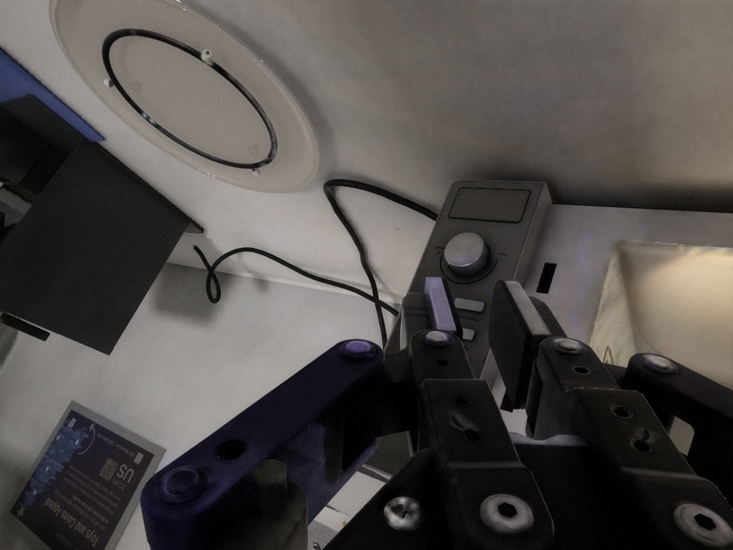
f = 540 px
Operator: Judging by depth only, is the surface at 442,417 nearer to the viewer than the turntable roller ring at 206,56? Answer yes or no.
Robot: Yes.
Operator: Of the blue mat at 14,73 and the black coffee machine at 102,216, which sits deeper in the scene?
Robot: The black coffee machine is more distant.
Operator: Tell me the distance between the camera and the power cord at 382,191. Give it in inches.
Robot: Depth: 20.9 inches.
